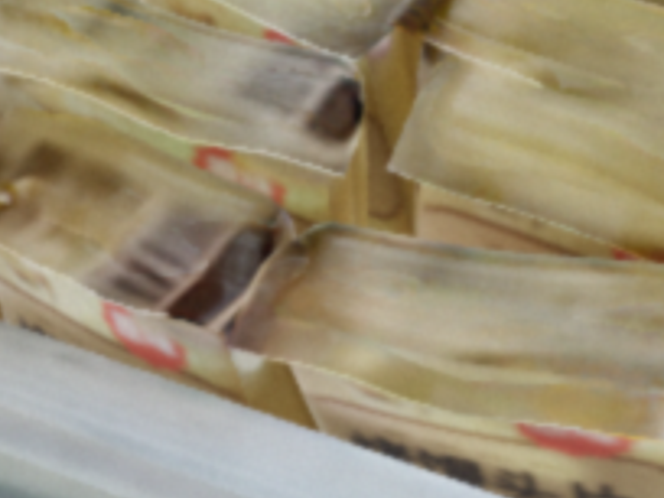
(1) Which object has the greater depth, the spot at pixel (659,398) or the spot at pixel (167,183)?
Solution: The spot at pixel (167,183)
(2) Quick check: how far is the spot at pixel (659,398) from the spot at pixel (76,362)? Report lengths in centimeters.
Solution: 6.3 centimetres
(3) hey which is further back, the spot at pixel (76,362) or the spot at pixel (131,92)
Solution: The spot at pixel (131,92)
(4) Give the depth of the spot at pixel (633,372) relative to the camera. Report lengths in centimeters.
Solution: 15.8 centimetres
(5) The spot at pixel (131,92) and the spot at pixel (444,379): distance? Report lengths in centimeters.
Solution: 6.2 centimetres
